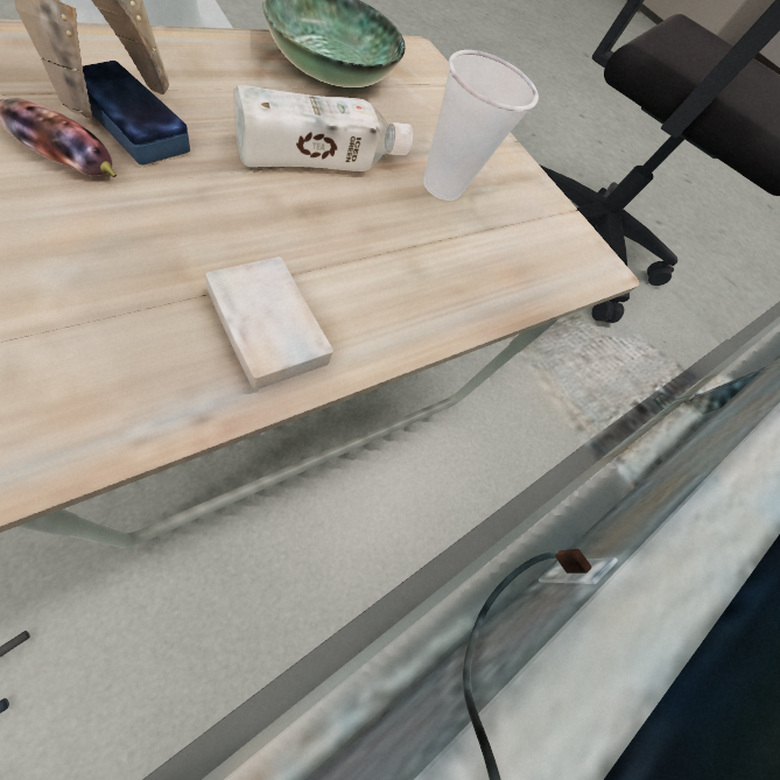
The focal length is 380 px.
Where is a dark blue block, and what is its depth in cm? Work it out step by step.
Pixel: (135, 123)
Edges: (110, 134), (151, 93)
Apparent size = √((151 − 110)² + (134 − 93)²) = 58 px
Actual size ≈ 6.3 cm
Distance from the camera = focal length × actual size ÷ apparent size = 380 × 6.3 ÷ 58 = 41.3 cm
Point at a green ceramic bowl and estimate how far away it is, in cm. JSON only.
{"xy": [343, 32], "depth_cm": 60.1}
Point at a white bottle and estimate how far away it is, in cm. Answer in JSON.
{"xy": [268, 131], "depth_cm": 40.5}
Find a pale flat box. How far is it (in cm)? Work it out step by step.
Pixel: (253, 309)
Edges: (244, 264), (295, 376)
Apparent size = √((295 − 244)² + (376 − 264)²) = 123 px
Actual size ≈ 11.6 cm
Distance from the camera = focal length × actual size ÷ apparent size = 380 × 11.6 ÷ 123 = 35.8 cm
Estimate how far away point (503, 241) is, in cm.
49.2
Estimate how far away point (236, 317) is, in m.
0.325
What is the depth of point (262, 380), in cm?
31.5
